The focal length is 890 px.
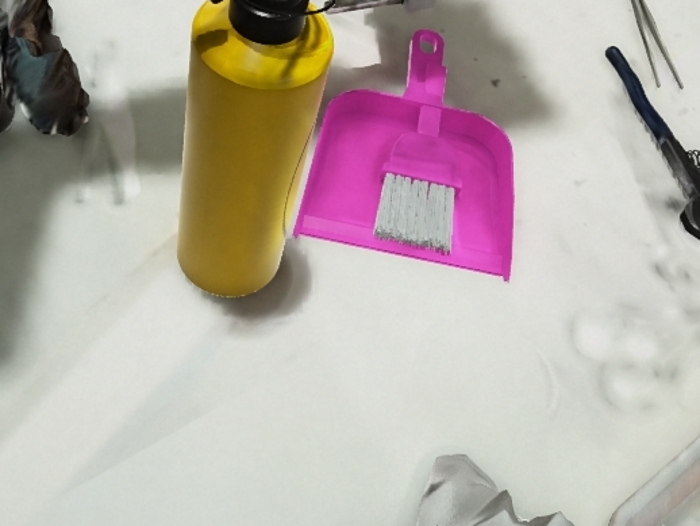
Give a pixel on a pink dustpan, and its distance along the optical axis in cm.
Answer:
[481,210], 57.1 cm

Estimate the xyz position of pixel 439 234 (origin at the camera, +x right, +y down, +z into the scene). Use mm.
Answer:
(55, -17, 540)

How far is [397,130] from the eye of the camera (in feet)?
1.946

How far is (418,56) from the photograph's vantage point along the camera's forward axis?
1.979 feet

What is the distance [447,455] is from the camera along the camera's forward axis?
481mm

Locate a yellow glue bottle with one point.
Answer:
(270, 93)

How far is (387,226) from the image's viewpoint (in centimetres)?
53.8

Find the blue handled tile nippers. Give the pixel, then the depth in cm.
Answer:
(699, 208), 59.8 cm

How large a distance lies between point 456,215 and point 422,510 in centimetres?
19.2

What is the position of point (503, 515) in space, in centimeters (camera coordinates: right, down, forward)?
(7.5, 12.4, 44.0)

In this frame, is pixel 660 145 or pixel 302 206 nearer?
pixel 302 206

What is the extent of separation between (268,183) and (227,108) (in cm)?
5.3

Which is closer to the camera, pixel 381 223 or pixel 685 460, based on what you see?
pixel 685 460

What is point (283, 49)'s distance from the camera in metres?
0.358

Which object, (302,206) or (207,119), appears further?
(302,206)

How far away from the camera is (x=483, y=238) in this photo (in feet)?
1.836

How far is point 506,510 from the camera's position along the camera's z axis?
1.457ft

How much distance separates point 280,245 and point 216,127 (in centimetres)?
11.3

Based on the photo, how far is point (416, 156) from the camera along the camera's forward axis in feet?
1.858

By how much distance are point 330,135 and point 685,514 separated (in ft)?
1.004
